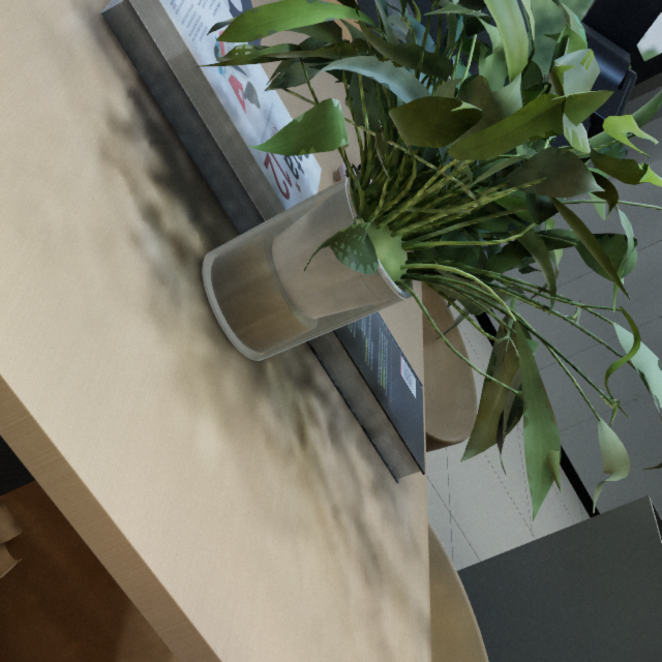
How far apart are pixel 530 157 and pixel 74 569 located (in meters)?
0.61

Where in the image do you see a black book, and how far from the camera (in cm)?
(388, 373), 135.8 cm

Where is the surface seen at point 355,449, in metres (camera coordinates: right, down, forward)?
(0.023, 0.110, 1.262)

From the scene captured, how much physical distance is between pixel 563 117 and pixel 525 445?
0.866 ft

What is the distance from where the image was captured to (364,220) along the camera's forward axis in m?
1.05

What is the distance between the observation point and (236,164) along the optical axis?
1170mm

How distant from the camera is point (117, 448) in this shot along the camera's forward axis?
829mm

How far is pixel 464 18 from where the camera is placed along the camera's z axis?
1045 millimetres

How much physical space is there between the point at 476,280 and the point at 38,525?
52.1 cm

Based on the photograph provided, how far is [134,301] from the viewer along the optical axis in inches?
37.25

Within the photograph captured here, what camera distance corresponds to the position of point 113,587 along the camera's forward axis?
54.09 inches

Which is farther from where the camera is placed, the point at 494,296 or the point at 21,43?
the point at 494,296

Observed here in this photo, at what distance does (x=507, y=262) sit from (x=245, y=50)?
0.882 feet

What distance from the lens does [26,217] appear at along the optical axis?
0.85 m

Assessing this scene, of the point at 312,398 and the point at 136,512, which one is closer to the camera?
the point at 136,512

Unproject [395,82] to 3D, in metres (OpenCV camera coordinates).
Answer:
(0.047, -0.181, 0.983)

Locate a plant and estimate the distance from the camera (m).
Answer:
(386, 97), 1.045 m

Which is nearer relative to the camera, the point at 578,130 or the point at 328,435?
the point at 578,130

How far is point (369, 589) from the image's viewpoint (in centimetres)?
113.6
